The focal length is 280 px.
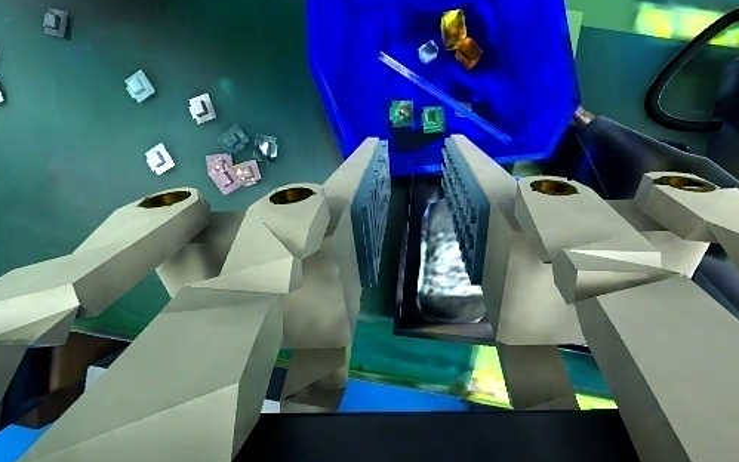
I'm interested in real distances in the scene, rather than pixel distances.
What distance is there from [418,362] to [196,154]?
195 millimetres

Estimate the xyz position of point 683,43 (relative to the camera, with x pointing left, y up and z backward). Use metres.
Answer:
(-0.189, 0.113, -0.135)

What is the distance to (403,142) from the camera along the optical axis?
0.169 m

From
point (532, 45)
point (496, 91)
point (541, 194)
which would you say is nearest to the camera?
point (541, 194)

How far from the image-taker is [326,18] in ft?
0.451

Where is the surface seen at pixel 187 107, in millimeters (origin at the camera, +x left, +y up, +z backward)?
(112, 80, -194)

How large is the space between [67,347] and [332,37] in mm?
976

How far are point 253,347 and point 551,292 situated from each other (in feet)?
0.130

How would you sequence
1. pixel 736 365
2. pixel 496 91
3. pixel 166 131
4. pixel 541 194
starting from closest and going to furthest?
1. pixel 736 365
2. pixel 541 194
3. pixel 496 91
4. pixel 166 131

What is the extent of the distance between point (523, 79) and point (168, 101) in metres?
0.220

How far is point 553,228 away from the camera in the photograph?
2.9 centimetres

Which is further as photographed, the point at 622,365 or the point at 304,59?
the point at 304,59

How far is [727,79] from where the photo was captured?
0.128 metres

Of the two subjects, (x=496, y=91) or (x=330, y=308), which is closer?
(x=330, y=308)

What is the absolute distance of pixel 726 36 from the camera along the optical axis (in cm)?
13.0

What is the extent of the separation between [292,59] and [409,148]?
0.303 feet

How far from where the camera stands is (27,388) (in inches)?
28.07

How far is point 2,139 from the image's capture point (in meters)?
0.218

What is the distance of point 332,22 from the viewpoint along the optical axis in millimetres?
144

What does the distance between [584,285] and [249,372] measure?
0.026 meters

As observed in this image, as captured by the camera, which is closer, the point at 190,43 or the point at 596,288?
the point at 596,288

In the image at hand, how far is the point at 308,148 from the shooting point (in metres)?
0.182

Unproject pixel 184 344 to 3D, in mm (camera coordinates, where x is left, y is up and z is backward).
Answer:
(12, -7, -21)
